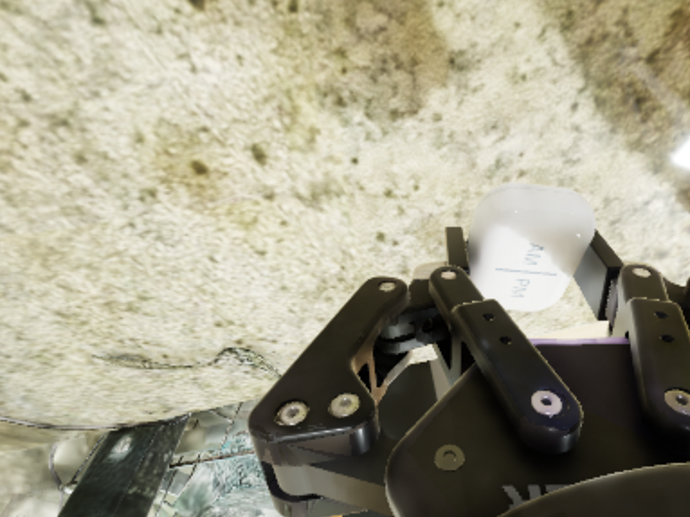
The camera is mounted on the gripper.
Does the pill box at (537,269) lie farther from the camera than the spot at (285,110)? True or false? false
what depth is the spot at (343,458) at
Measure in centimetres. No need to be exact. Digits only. 8
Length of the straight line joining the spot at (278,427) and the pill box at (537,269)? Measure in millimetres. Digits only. 106
